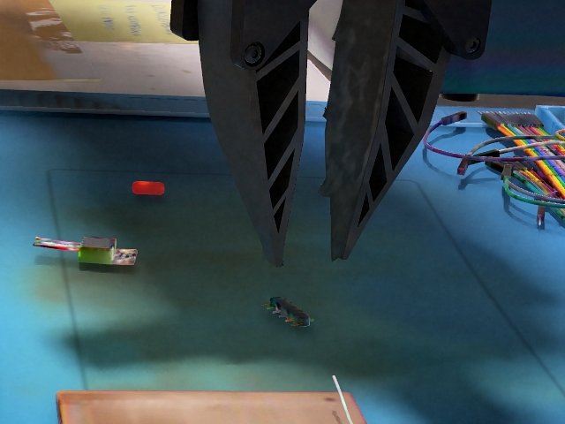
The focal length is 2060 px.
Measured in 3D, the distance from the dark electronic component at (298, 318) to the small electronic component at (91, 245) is 6.7 centimetres.
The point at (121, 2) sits 89.6 centimetres from the camera.
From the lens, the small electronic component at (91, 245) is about 56.7 centimetres away.
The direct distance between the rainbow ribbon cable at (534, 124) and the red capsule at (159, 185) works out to 16.1 centimetres.
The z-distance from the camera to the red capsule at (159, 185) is 63.0 centimetres.
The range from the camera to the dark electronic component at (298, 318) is 53.6 centimetres.
